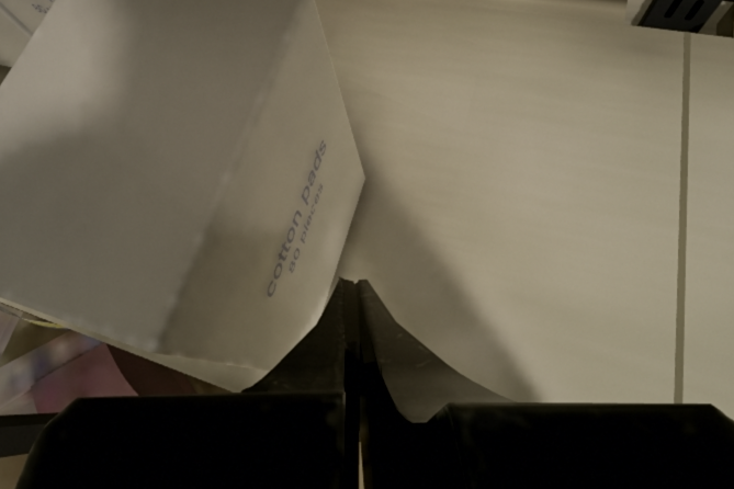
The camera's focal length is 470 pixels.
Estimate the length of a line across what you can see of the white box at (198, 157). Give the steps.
Actual size: about 15.5 cm
Opposite edges: (1, 85), (353, 214)
Size in pixels = sqrt((353 - 1)^2 + (214 - 85)^2) = 375 px
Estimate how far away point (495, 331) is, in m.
0.23
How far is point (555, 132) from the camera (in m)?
0.27
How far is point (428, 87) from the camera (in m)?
0.29
